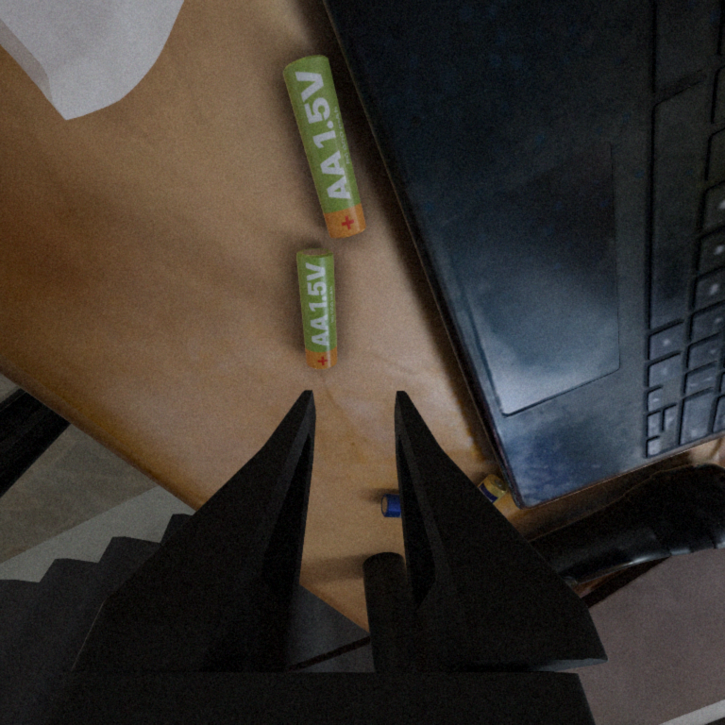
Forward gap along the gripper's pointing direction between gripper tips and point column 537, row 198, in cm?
5.0
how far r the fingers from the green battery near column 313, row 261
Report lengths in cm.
5.4
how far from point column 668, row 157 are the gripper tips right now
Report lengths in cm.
14.2
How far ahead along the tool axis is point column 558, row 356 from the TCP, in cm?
3.9
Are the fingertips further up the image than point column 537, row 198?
no
